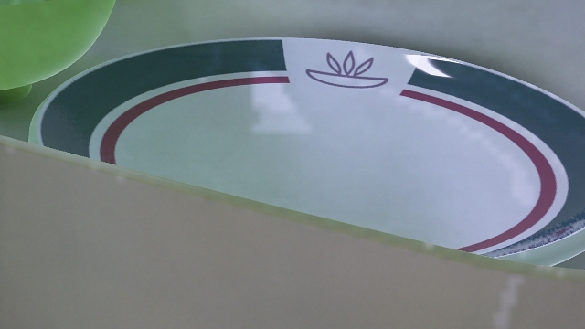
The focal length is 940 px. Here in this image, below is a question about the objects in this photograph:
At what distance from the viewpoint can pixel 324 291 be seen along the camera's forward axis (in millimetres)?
148

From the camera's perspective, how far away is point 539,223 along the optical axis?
27.3 centimetres

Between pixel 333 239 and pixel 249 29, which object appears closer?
pixel 333 239

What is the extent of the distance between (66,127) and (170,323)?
15.3cm

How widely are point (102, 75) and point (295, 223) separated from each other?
214 millimetres

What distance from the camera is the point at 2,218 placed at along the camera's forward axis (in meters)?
0.170

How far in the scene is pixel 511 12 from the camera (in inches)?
14.66

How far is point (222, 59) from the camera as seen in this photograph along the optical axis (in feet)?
1.238

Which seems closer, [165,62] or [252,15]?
[165,62]

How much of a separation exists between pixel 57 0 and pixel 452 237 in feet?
0.536

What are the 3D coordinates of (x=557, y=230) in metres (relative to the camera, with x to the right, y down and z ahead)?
(0.074, 0.018, 0.262)

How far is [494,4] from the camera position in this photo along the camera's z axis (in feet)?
1.226

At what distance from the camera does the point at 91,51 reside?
1.453ft

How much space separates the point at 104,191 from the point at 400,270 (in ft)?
0.169

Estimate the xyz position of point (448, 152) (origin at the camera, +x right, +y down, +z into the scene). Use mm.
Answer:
(55, -4, 330)

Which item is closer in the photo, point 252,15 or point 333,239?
point 333,239

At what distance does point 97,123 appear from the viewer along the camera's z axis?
1.041 feet

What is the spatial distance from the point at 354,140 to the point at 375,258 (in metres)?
0.198

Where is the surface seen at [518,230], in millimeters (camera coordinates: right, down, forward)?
(65, 19, 270)

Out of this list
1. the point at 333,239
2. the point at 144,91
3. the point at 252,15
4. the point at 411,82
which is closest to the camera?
the point at 333,239

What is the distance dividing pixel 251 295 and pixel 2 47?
211mm

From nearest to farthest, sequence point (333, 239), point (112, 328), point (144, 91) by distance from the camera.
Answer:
point (333, 239)
point (112, 328)
point (144, 91)

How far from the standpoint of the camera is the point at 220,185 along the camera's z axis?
0.967 feet
